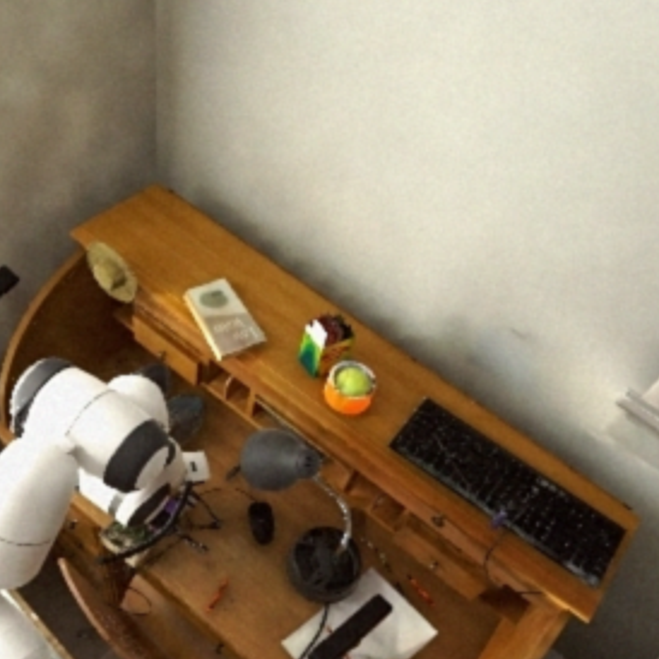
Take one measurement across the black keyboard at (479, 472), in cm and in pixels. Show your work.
Physical size ≈ 42.2 cm
Opposite edges: (406, 423), (610, 560)
Size in the image = √((610 − 406)² + (560 − 423)²) = 246 px
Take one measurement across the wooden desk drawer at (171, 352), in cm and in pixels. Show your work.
Physical size ≈ 21.4 cm
Opposite edges: (132, 321), (201, 375)
Size in the image = √((201 − 132)² + (375 − 321)²) = 88 px
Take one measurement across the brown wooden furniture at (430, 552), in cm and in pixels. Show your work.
Physical size ≈ 20.1 cm
Opposite edges: (400, 529), (481, 591)
Size in the image = √((481 − 400)² + (591 − 529)²) = 102 px
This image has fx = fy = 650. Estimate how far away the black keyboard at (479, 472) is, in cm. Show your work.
Distance = focal length × physical size / size in the image = 650 × 42.2 / 246 = 111.5 cm
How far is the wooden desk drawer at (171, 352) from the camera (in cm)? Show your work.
Distance = focal length × physical size / size in the image = 650 × 21.4 / 88 = 158.1 cm
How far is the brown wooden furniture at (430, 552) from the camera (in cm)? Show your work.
Distance = focal length × physical size / size in the image = 650 × 20.1 / 102 = 128.1 cm
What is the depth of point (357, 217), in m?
1.33
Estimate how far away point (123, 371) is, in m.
1.71
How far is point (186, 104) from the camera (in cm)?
143.8
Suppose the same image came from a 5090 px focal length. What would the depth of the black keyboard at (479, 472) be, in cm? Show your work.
Distance = focal length × physical size / size in the image = 5090 × 42.2 / 246 = 873.2 cm
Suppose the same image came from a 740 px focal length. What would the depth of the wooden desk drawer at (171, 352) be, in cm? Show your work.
Distance = focal length × physical size / size in the image = 740 × 21.4 / 88 = 180.0 cm
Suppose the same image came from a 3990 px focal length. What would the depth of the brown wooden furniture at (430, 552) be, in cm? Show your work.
Distance = focal length × physical size / size in the image = 3990 × 20.1 / 102 = 786.3 cm
